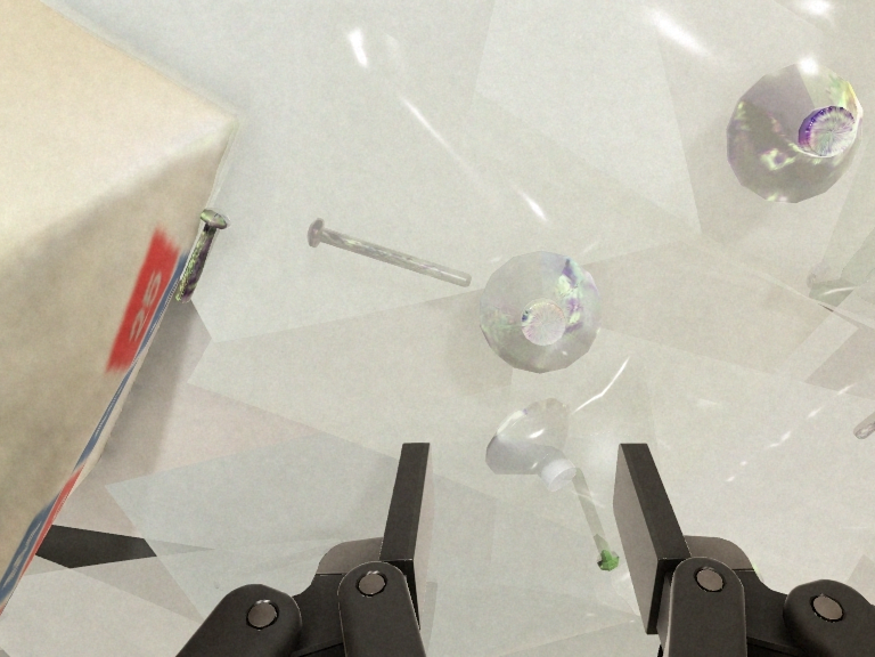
TCP to the spot at (188, 280), side/vertical/depth components in inches? Roughly is fine. Just the number. Use signs: + is right and up and forward.
=> [-3, 2, 0]
From the fingertips, how far forward (along the gripper axis) is the spot at (141, 370) in inches? Roughly is fine. Just the number.
=> 1
Would the gripper have to move left or right to meet the spot at (203, 114)?
=> left
How do I reposition the tool tip sideways and up or down so it's aimed at the spot at (141, 370) in inches? Roughly is fine. Just the number. Count right and up as positive.
=> [-4, 1]
